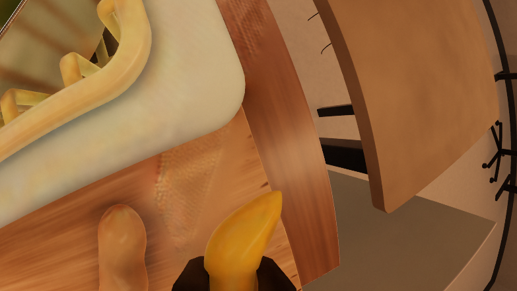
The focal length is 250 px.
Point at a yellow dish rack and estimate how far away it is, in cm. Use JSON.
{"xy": [103, 86], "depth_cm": 5.7}
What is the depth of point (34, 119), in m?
0.054
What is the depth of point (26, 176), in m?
0.064
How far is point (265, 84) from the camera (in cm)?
16.8
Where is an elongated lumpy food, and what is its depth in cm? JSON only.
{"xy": [118, 285], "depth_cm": 13.0}
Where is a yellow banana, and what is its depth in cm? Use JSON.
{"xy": [249, 244], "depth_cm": 10.6}
